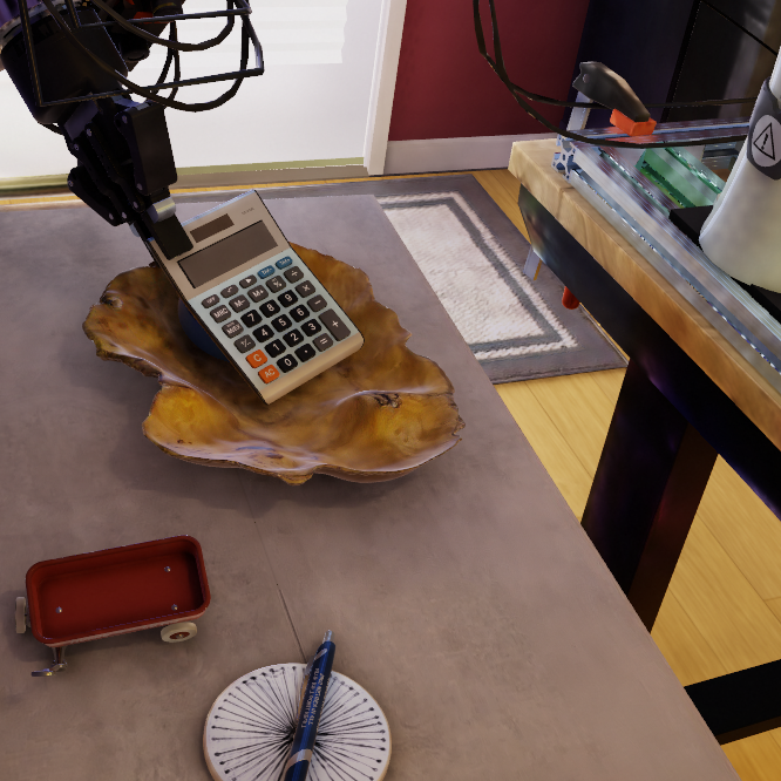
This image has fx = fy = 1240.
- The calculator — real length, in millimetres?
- 144 mm.
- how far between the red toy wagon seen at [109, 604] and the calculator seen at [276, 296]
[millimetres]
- 285 mm.
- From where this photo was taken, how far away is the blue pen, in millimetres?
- 688 mm.
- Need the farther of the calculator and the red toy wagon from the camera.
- The calculator.
